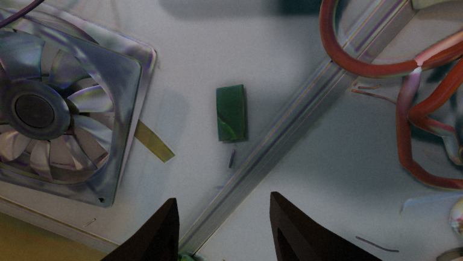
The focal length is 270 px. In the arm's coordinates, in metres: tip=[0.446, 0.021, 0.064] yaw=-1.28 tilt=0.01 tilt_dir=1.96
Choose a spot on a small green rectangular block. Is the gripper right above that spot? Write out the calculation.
Small green rectangular block: at (231, 93)
Spot straight below the gripper: (219, 114)
Error right in the image ≈ 0.010 m
Error up in the image ≈ 0.016 m
Image right, in the arm's axes = (cos(yaw), sin(yaw)) = (cos(-1.28), sin(-1.28)) = (0.287, -0.958)
Image up, in the arm's axes = (-sin(yaw), cos(yaw)) = (0.958, 0.287)
Move = error right × image right + error up × image up = 0.010 × (0.287, -0.958) + 0.016 × (0.958, 0.287) = (0.018, -0.005) m
Target = tip + move = (0.446, 0.021) + (0.018, -0.005) = (0.464, 0.016) m
Distance to move = √(0.018² + (-0.005)²) = 0.019 m
Lined up (within 0.02 m)? 0.019 < 0.02, so yes
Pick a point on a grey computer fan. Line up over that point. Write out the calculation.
Grey computer fan: at (36, 116)
Spot straight below the gripper: (219, 114)
Error right in the image ≈ -0.121 m
Error up in the image ≈ 0.013 m
Image right, in the arm's axes = (cos(yaw), sin(yaw)) = (cos(-1.28), sin(-1.28)) = (0.287, -0.958)
Image up, in the arm's axes = (-sin(yaw), cos(yaw)) = (0.958, 0.287)
Move = error right × image right + error up × image up = -0.121 × (0.287, -0.958) + 0.013 × (0.958, 0.287) = (-0.022, 0.120) m
Target = tip + move = (0.446, 0.021) + (-0.022, 0.120) = (0.424, 0.141) m
Distance to move = √((-0.022)² + 0.120²) = 0.122 m
Lined up before the move (within 0.02 m)? 0.122 ≥ 0.02, so no
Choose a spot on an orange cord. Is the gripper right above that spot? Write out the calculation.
Orange cord: at (428, 61)
Spot straight below the gripper: (219, 114)
Error right in the image ≈ 0.144 m
Error up in the image ≈ 0.036 m
Image right, in the arm's axes = (cos(yaw), sin(yaw)) = (cos(-1.28), sin(-1.28)) = (0.287, -0.958)
Image up, in the arm's axes = (-sin(yaw), cos(yaw)) = (0.958, 0.287)
Move = error right × image right + error up × image up = 0.144 × (0.287, -0.958) + 0.036 × (0.958, 0.287) = (0.076, -0.128) m
Target = tip + move = (0.446, 0.021) + (0.076, -0.128) = (0.522, -0.107) m
Distance to move = √(0.076² + (-0.128)²) = 0.149 m
Lined up (within 0.02 m)? 0.149 ≥ 0.02, so no
